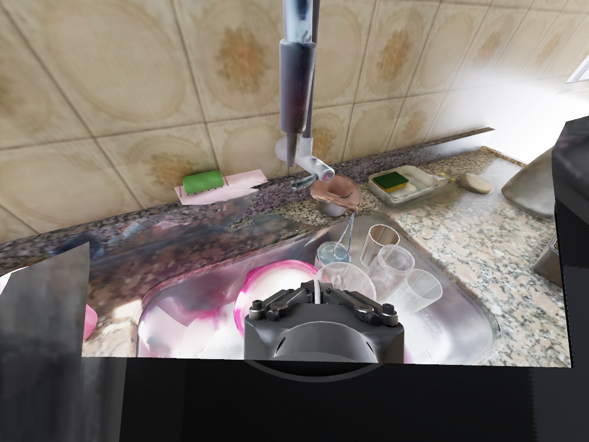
Distance of the clear jar at <392, 272> from the lens in inches? Say it as you would aloud. -> Fifteen inches
Distance of the surface at <250, 346> from the lens in inches? Say it as you would aloud. -> Four inches
Distance of the sponge tray at <419, 181> from the lens in inches? Say it as you would aloud. -> Twenty-three inches
Distance of the beige oval block at <479, 185> from the lens in inches? Say it as you would aloud. -> Twenty-two inches
